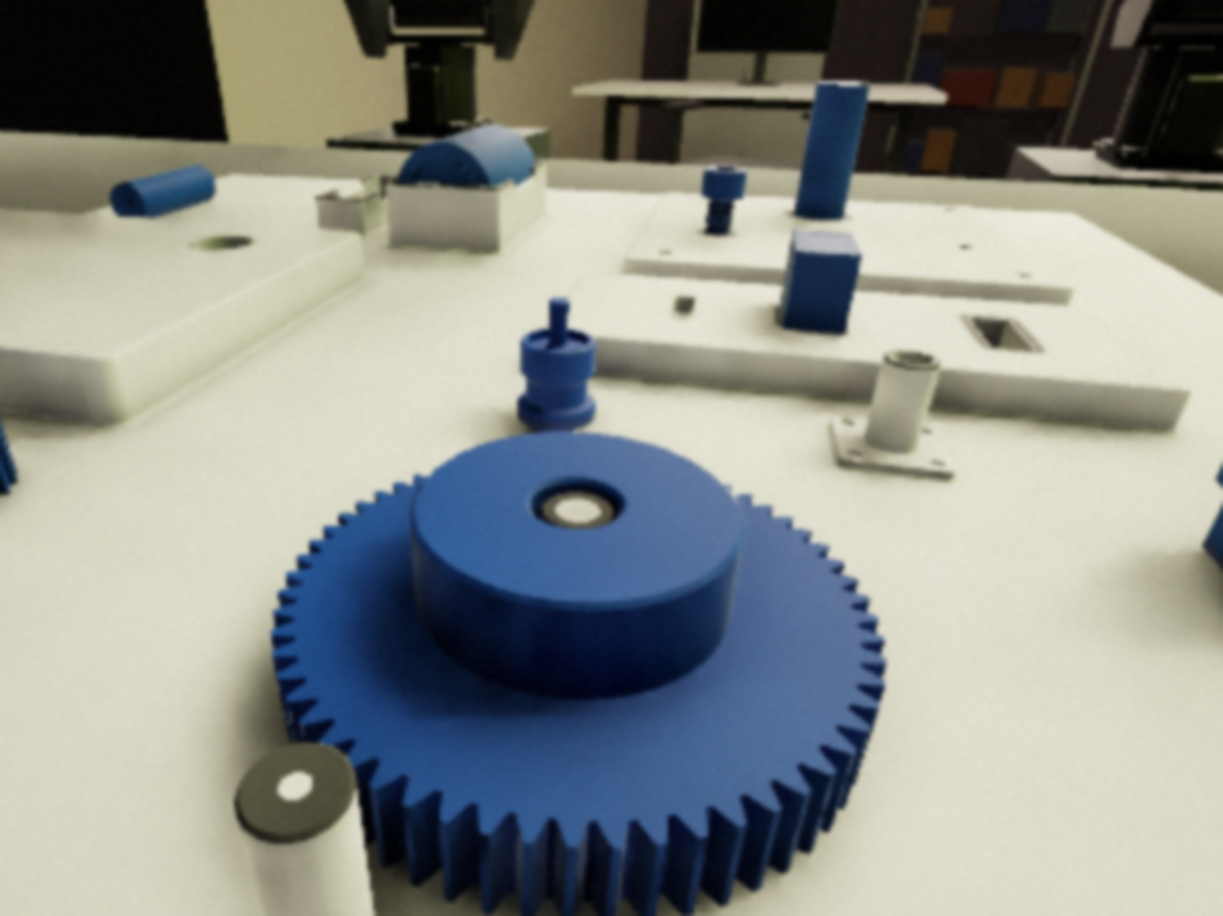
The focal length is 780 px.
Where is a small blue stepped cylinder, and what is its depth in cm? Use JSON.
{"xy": [573, 365], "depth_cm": 13.4}
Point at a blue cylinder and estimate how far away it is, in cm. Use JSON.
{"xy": [822, 154], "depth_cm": 25.1}
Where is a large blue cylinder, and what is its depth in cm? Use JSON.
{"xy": [455, 160], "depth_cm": 24.7}
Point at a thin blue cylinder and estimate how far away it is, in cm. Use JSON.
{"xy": [125, 200], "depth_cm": 29.1}
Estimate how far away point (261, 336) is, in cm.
17.9
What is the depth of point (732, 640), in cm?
7.6
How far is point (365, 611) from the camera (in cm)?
8.0
